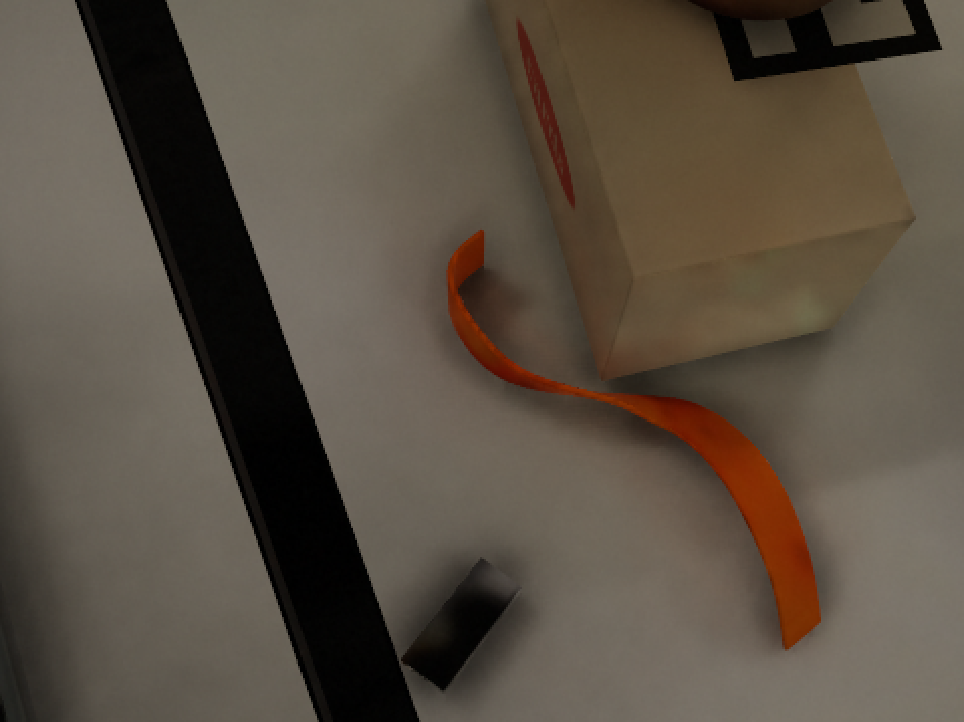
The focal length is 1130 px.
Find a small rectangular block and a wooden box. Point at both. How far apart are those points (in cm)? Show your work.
Small rectangular block: at (485, 587), depth ≈ 28.0 cm
Wooden box: at (741, 142), depth ≈ 26.2 cm
Difference in the image plane ≈ 12.2 cm
Depth difference = 28.0 − 26.2 = 1.8 cm
Straight-line distance = √(difference in the image plane² + depth difference²) = √(12.2² + 1.8²) = 12.3 cm
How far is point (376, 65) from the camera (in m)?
0.329
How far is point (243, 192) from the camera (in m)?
0.313
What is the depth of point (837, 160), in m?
0.264
